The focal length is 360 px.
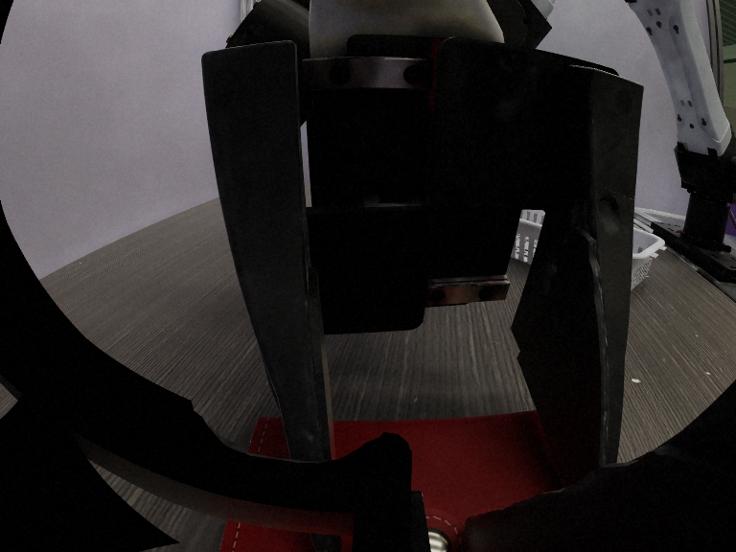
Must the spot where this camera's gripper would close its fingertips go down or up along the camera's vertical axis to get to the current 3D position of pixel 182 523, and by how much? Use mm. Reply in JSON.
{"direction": "down", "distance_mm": 31}

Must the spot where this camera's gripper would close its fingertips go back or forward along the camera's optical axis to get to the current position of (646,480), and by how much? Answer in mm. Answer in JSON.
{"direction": "back", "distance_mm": 47}

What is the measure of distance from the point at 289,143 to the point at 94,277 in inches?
12.56

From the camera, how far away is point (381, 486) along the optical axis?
0.085ft

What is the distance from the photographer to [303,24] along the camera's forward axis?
0.434 feet

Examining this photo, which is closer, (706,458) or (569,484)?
(706,458)

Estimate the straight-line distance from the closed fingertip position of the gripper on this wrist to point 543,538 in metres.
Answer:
0.037

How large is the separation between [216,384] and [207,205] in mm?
462

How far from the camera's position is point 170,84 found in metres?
0.467

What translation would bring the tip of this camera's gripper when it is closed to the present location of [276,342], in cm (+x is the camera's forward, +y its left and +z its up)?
(0.3, 3.3, 3.8)

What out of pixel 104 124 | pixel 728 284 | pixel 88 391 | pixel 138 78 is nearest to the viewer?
pixel 88 391

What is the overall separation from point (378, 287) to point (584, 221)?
0.069 metres

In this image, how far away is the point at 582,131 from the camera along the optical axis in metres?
0.079

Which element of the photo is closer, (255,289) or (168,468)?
(168,468)

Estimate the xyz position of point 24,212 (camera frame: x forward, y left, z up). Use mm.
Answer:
(266, 383, 71)

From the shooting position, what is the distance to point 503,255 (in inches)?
5.27

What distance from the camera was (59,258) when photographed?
1.065 ft

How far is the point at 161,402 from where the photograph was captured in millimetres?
15

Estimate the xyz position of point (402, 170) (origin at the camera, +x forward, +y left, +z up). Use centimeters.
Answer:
(11.2, -1.1, 3.4)

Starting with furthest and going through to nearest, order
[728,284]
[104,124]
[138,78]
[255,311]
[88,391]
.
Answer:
[138,78], [104,124], [728,284], [255,311], [88,391]

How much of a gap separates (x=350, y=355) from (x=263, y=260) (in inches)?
4.67

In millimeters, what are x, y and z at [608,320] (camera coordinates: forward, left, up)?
(75, -59, -11)

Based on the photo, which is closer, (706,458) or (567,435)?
(706,458)

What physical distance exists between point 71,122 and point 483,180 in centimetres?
47.7

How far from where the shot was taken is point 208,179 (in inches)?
24.42

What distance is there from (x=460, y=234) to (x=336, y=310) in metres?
0.054

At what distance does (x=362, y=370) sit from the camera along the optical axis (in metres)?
0.171
